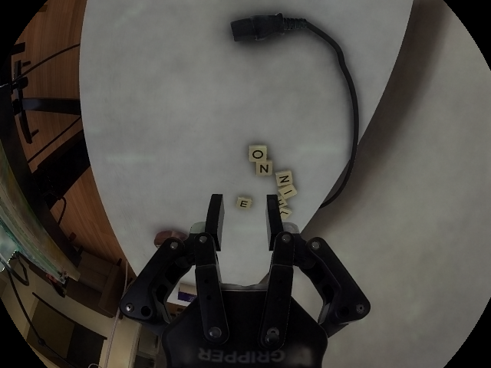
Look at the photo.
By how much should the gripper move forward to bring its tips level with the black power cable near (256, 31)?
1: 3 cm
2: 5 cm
2
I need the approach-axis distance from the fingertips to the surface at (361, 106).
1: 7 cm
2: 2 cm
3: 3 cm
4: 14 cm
1
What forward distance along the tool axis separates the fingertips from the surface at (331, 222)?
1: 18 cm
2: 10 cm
2
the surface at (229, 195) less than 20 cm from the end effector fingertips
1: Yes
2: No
1
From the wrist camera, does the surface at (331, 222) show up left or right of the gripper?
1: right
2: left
1
